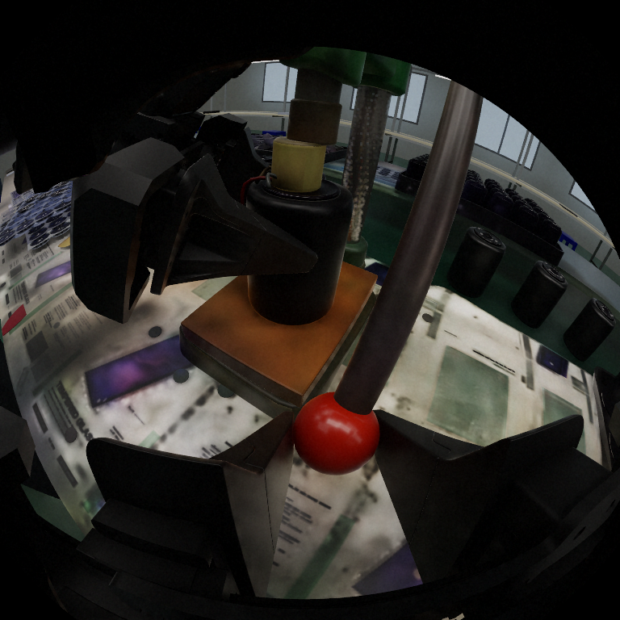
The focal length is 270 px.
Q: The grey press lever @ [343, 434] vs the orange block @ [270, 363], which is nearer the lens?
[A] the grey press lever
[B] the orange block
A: [A] the grey press lever
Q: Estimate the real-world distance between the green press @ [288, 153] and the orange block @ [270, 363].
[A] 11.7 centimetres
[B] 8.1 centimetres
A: [A] 11.7 centimetres
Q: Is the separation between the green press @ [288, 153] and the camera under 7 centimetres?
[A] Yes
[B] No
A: [B] No
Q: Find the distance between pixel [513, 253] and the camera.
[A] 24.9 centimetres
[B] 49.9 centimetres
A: [B] 49.9 centimetres
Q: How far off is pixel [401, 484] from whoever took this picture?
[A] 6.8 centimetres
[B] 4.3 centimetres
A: [A] 6.8 centimetres
